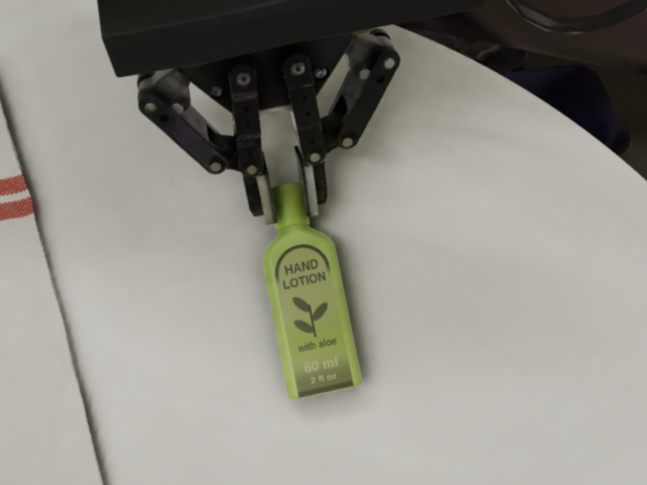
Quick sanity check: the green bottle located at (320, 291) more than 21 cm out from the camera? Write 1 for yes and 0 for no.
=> 1
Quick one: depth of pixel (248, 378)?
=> about 44.3 cm
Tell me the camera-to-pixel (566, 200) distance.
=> about 46.3 cm
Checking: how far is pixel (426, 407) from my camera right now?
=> about 44.5 cm
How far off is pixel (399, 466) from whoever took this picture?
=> about 44.1 cm
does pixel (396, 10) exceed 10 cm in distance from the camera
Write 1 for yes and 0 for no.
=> 1
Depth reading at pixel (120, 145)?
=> about 45.5 cm
